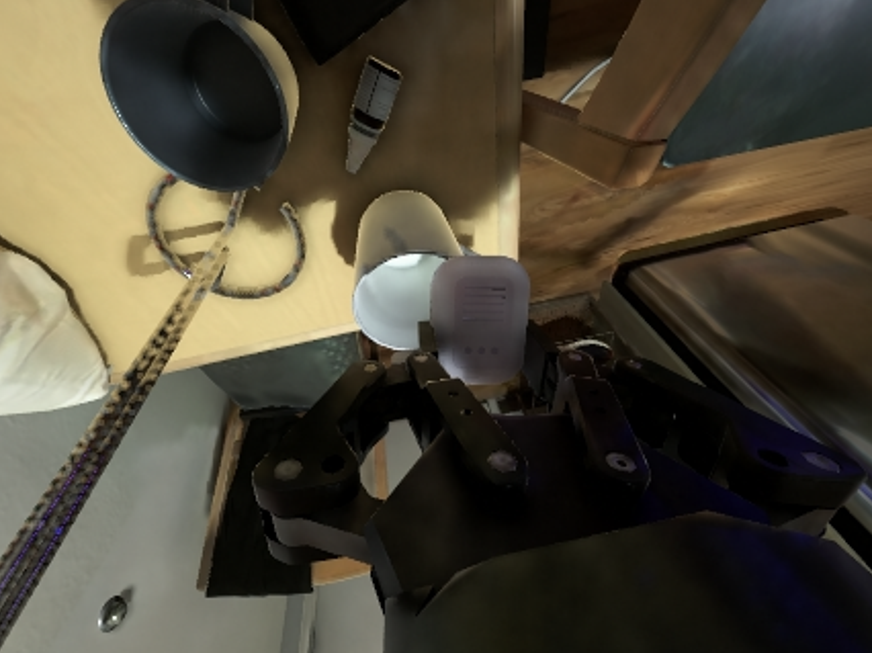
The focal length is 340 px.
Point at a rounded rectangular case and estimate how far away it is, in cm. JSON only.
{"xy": [492, 316], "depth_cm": 15.1}
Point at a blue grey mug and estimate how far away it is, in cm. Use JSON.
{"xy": [185, 103], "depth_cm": 23.2}
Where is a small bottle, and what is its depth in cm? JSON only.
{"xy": [381, 91], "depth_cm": 23.4}
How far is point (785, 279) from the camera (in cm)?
100.7
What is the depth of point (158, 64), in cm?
20.3
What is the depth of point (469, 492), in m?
0.075
